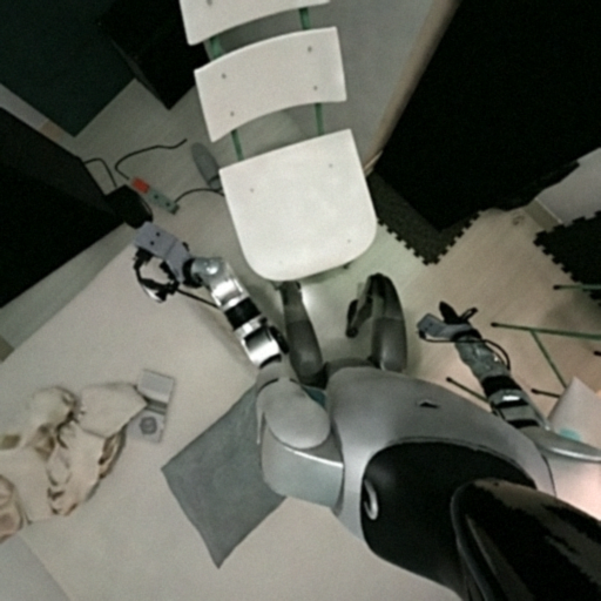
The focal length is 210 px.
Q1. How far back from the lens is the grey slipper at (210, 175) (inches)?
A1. 41.4 inches

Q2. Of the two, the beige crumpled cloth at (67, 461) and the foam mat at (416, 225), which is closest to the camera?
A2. the beige crumpled cloth

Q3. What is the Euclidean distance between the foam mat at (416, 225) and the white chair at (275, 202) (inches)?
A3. 31.3 inches

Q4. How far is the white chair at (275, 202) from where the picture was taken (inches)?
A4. 27.2 inches

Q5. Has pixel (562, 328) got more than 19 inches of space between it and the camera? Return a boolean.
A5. true

